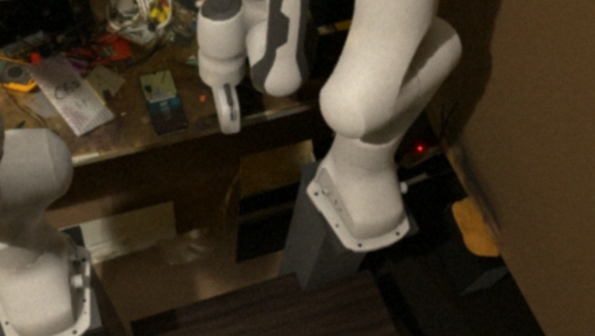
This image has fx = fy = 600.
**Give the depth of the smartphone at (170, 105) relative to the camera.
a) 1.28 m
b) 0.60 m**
a

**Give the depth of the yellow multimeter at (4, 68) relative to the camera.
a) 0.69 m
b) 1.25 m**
b

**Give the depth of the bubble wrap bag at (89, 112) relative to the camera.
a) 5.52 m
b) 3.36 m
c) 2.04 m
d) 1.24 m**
d

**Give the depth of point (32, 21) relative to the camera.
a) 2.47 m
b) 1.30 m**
b

